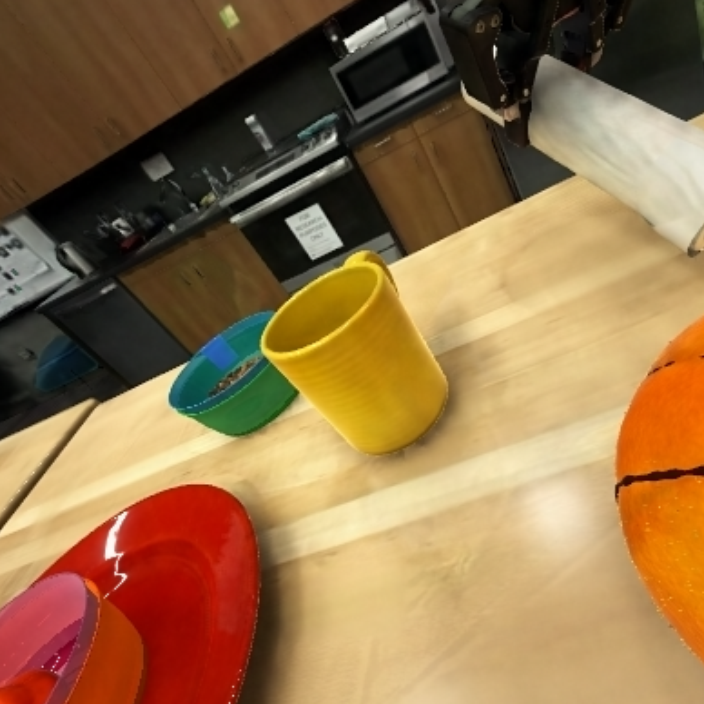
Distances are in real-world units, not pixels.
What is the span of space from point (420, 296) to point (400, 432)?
0.182 meters

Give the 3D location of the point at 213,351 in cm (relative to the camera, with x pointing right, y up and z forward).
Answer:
(-13.1, 0.4, 46.9)

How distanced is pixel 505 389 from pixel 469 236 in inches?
9.29

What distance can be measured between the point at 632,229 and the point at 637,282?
0.228 ft

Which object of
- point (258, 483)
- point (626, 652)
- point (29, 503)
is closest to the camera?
point (626, 652)

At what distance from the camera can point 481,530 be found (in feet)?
0.728

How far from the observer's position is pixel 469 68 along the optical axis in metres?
0.238

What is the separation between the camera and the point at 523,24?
0.228 metres

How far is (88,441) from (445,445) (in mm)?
508

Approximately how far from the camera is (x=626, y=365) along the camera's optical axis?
23.7 centimetres

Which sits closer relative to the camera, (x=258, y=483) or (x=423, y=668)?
(x=423, y=668)

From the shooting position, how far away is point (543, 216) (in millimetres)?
405

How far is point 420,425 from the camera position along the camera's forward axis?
28.1 centimetres

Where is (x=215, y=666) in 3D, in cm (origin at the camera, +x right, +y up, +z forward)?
(-6.2, -14.9, 23.6)

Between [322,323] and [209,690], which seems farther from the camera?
[322,323]

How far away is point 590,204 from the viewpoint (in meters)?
0.375

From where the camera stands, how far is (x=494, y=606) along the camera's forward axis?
0.194 m

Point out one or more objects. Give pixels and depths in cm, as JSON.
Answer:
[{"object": "orange bowl", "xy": [97, 688], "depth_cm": 24.0}, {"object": "yellow mug", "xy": [383, 356], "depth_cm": 25.3}, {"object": "green bowl", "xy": [256, 398], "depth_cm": 38.3}, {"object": "blue bowl", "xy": [240, 349], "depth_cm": 47.6}, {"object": "white paper roll", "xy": [703, 195], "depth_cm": 20.0}]
